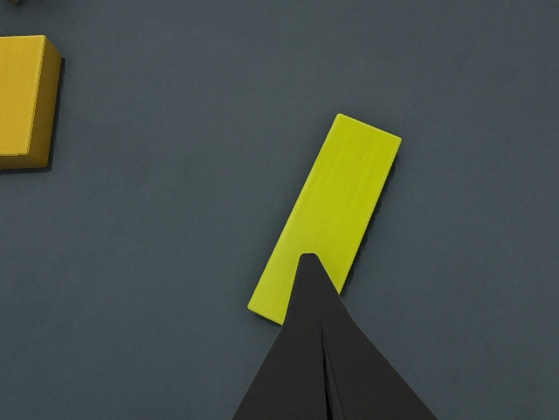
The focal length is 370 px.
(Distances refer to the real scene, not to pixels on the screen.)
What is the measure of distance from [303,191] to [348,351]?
0.088 m

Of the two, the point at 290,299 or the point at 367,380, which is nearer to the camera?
the point at 367,380

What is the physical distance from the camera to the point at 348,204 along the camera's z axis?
0.151 m

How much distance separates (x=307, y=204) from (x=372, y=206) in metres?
0.026

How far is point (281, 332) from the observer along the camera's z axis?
0.255 feet

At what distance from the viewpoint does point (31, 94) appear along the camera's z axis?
0.164 meters

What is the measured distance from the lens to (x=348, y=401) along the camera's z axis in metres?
0.061

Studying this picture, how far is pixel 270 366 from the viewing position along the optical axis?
0.069m

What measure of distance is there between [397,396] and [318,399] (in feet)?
0.044

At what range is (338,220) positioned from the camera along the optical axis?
5.88 inches

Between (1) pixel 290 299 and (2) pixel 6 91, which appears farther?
(2) pixel 6 91

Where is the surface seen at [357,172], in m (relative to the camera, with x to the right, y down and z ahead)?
(0.033, -0.016, 0.155)

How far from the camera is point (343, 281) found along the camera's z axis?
14.3 cm

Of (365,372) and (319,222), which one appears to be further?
(319,222)

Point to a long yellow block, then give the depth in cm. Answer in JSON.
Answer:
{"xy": [348, 165], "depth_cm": 15.6}

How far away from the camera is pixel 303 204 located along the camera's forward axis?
15.1cm

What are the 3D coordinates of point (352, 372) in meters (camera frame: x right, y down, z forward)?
(0.013, 0.029, 0.067)
